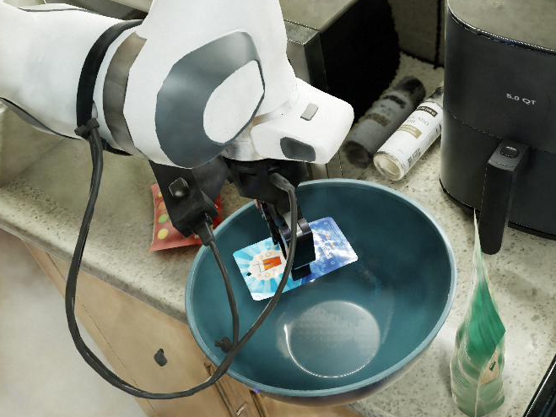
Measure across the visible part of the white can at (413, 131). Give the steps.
True span ~ 5.2 cm
Edges: (403, 122), (430, 145)
Apparent span = sqrt((430 - 403)**2 + (145 - 122)**2) = 35 px
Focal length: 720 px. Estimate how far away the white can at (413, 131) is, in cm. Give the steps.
Depth = focal length * true span / apparent span = 720 * 5.2 / 35 = 107.0 cm
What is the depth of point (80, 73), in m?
0.497
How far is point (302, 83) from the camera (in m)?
0.633
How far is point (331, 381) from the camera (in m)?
0.832
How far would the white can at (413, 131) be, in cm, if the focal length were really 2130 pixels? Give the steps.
Depth = focal length * true span / apparent span = 2130 * 5.2 / 35 = 316.5 cm
